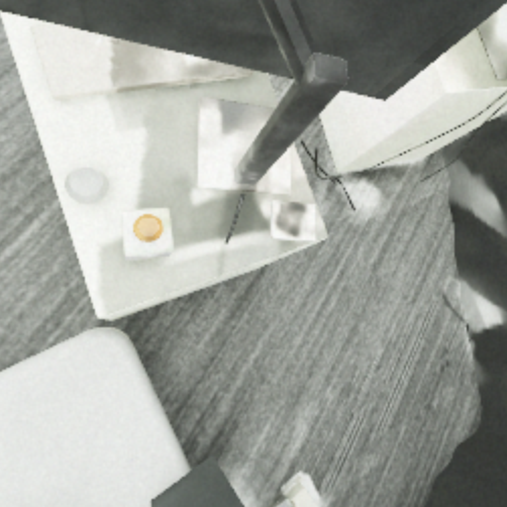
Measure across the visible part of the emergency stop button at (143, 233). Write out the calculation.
Real size ≈ 6.6 cm
Edges: (123, 236), (171, 231)
Apparent size = √((171 − 123)² + (236 − 231)²) = 48 px
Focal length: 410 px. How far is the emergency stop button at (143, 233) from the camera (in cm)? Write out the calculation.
Depth = focal length × real size / apparent size = 410 × 6.6 / 48 = 56.4 cm
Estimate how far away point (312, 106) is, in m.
0.46
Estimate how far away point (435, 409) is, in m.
1.37
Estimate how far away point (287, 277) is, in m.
1.27
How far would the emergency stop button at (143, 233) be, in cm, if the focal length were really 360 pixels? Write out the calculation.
Depth = focal length × real size / apparent size = 360 × 6.6 / 48 = 49.5 cm
